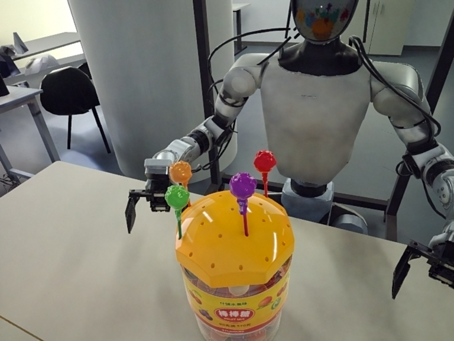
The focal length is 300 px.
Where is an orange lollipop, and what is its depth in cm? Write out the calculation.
Position in the image: (179, 169)
Endpoints: (169, 171), (190, 177)
Size in the image = sqrt((190 - 169)^2 + (177 - 171)^2) = 22 px
Real size: about 2.6 cm
Depth = focal length * real size / size in the image = 300 * 2.6 / 22 = 35.5 cm
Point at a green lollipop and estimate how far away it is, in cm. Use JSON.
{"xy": [177, 195], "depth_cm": 31.1}
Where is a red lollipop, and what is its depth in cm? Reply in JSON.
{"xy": [265, 167], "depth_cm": 36.1}
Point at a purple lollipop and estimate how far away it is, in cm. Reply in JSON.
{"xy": [243, 182], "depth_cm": 28.8}
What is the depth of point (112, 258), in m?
0.589
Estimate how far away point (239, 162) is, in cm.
232.4
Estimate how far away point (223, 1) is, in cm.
170.8
